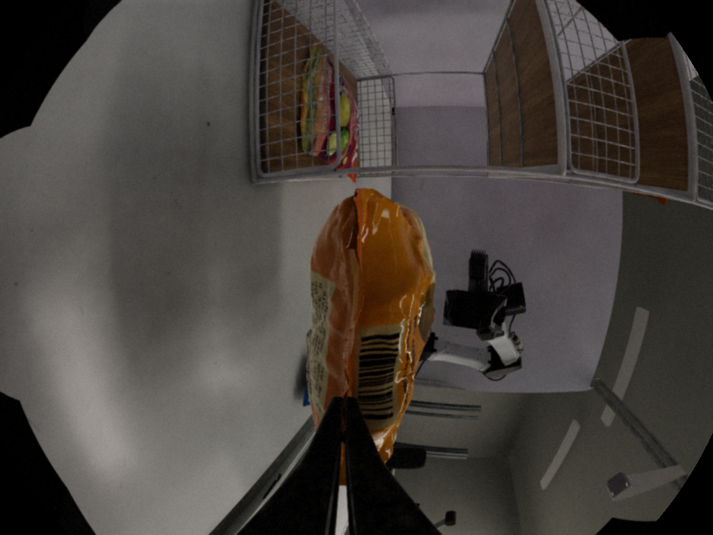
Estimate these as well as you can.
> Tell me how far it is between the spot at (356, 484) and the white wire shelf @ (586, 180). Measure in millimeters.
216
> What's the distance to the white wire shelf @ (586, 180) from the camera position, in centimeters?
13.6
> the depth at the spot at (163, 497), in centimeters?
10.4
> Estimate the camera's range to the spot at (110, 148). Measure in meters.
0.087
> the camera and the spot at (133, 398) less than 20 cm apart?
Yes.
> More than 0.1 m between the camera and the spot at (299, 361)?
Yes.
